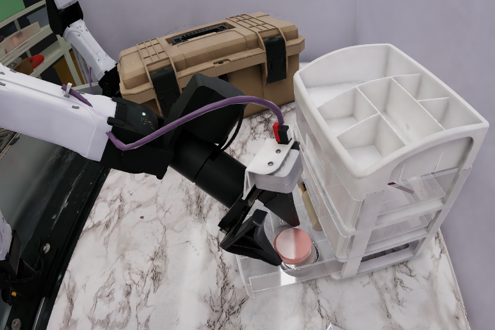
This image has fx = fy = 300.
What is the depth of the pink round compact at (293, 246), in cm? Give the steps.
Real size ≈ 5.5 cm
Opposite edges: (273, 246), (311, 246)
Size in pixels = 311 − 273 = 38 px
Depth = focal length × real size / size in pixels = 300 × 5.5 / 38 = 43.4 cm
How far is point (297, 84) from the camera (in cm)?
41.1
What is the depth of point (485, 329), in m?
0.300
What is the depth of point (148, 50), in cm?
62.8
